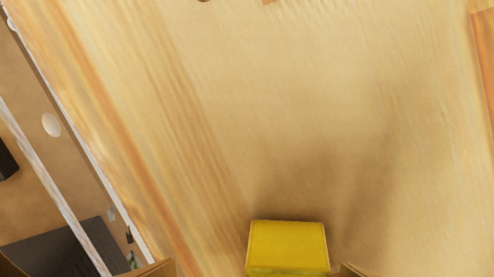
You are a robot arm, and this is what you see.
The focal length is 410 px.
How far to go forward till I'm level with the surface at column 344, row 47?
a. 2 in
b. 1 in
b. 1 in

Does the surface at column 154, row 213 lie left or right of the jaws?
a. right
b. left
b. left

Must the jaws be moved left so they line up with the surface at column 344, row 47?
a. No
b. Yes
a. No

